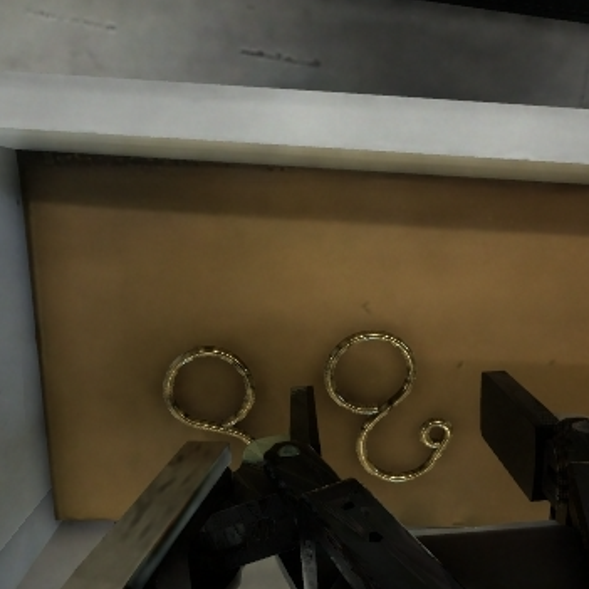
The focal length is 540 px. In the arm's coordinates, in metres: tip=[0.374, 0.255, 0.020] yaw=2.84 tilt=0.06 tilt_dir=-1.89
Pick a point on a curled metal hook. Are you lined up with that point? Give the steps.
Curled metal hook: pixel (385, 406)
Going straight down, the gripper lands at: (372, 362)
Error right in the image: about 0.005 m
Error up in the image: about -0.018 m
Image right, in the arm's axes = (cos(yaw), sin(yaw)) = (cos(2.84), sin(2.84)) = (-0.955, 0.297)
Image up, in the arm's axes = (-sin(yaw), cos(yaw)) = (-0.297, -0.955)
Move = error right * image right + error up * image up = 0.005 * (-0.955, 0.297) + (-0.018) * (-0.297, -0.955) = (0.001, 0.019) m
Target = tip + move = (0.374, 0.255) + (0.001, 0.019) = (0.375, 0.274) m
Length of the move = sqrt(0.001^2 + 0.019^2) = 0.019 m
Lined up (within 0.02 m)? 0.019 < 0.02, so yes
